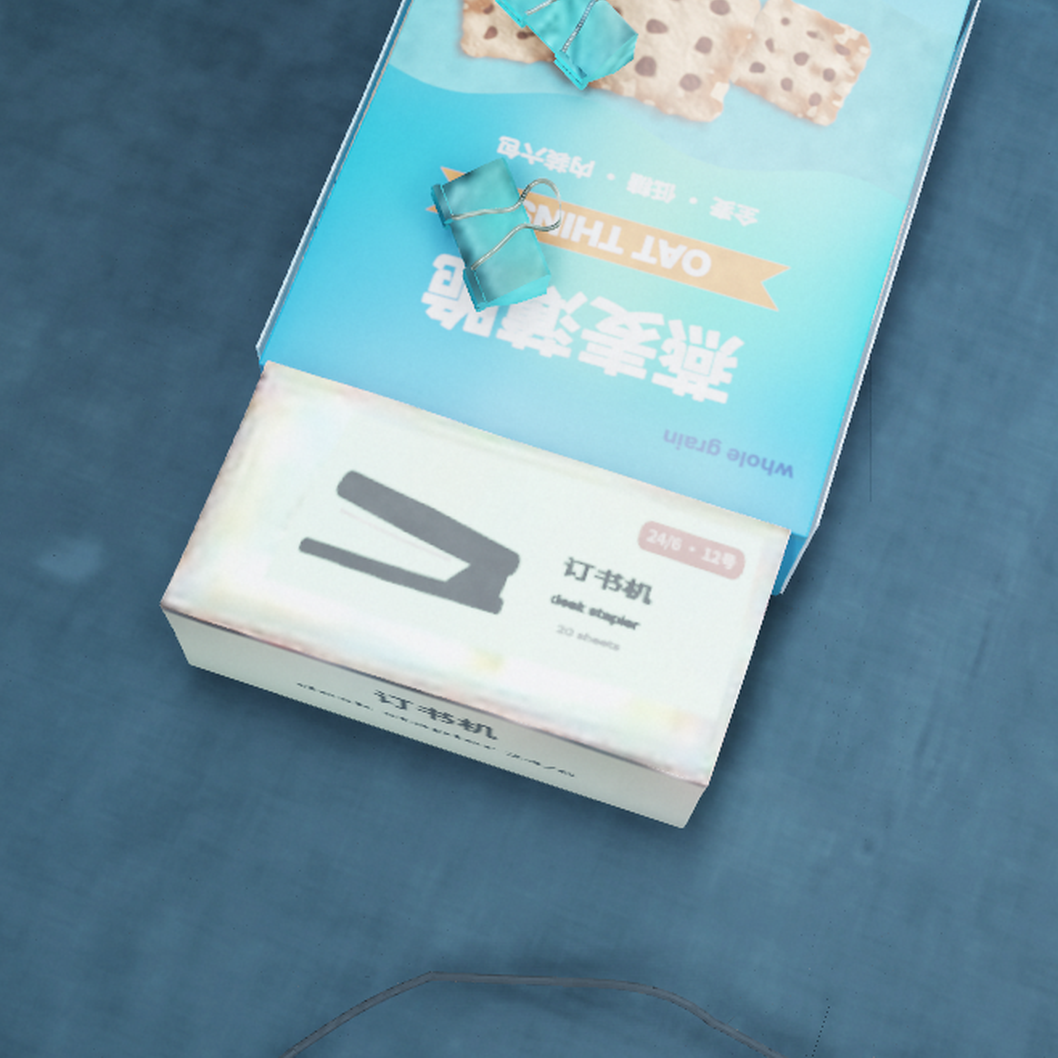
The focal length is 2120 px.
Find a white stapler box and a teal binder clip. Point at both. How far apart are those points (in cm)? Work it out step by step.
White stapler box: at (565, 570), depth: about 47.6 cm
Teal binder clip: at (492, 211), depth: about 49.7 cm
Gap in the image plane: about 8.5 cm
Depth gap = 49.7 - 47.6 = 2.1 cm
Total distance = sqrt(gap in the image plane^2 + depth gap^2) = sqrt(8.5^2 + 2.1^2) = 8.8 cm
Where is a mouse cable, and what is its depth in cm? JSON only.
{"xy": [333, 1023], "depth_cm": 48.8}
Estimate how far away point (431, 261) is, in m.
0.503
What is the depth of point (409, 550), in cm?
47.2
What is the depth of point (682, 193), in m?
0.518
